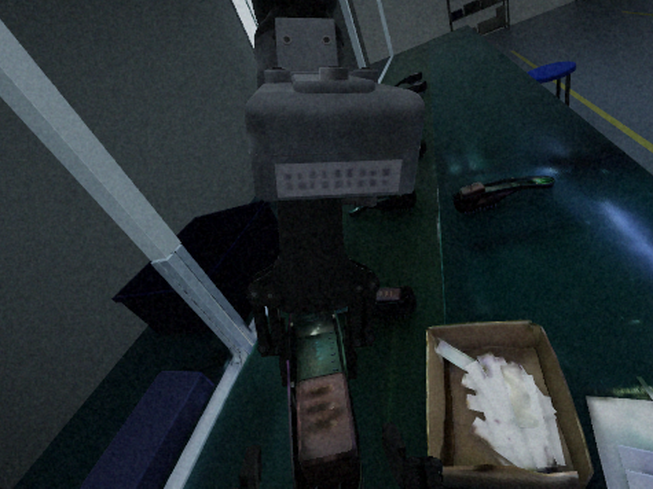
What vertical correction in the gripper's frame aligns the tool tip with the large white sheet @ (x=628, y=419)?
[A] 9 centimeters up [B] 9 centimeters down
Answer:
B
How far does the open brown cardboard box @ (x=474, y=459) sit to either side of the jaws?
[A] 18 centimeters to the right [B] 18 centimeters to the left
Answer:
A
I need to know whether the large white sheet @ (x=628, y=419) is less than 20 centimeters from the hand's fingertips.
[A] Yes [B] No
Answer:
B
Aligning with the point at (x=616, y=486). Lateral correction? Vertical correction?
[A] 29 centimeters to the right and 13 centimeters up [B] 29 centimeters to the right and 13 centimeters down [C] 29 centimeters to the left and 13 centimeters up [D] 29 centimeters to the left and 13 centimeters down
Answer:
B
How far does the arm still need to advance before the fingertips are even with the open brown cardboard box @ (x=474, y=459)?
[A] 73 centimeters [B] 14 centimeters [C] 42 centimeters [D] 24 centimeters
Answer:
B
